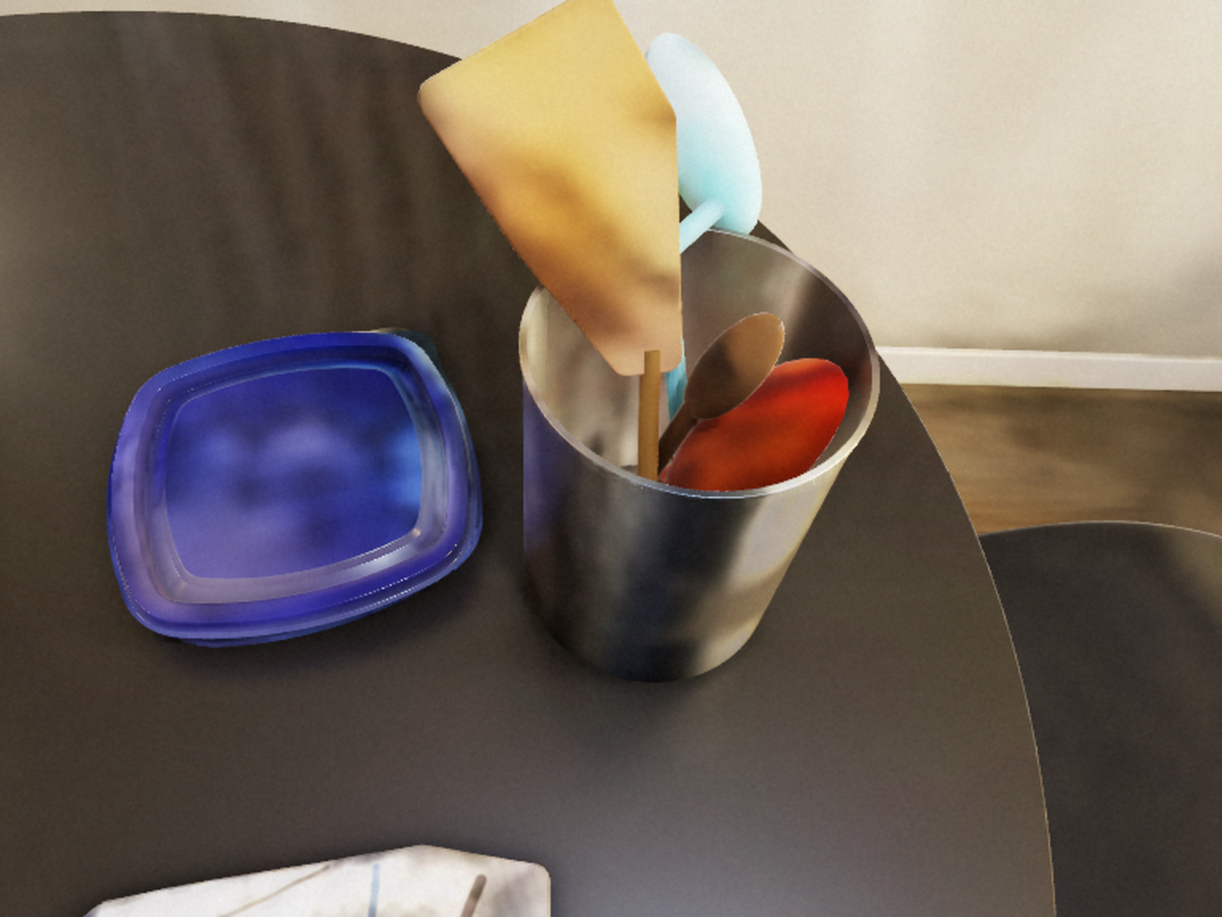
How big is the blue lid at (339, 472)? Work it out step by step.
Actual span ~ 17.5 cm
Edge pixels: (106, 519), (472, 446)
Apparent span = sqrt((472 - 106)**2 + (519 - 446)**2) = 373 px
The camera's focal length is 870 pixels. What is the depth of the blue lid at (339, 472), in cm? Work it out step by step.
Distance = focal length * actual span / apparent span = 870 * 17.5 / 373 = 40.8 cm
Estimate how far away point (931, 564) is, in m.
0.47
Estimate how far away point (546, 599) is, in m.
0.40
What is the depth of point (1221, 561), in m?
0.80
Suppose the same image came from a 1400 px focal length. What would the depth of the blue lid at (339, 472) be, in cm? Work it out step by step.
Distance = focal length * actual span / apparent span = 1400 * 17.5 / 373 = 65.7 cm
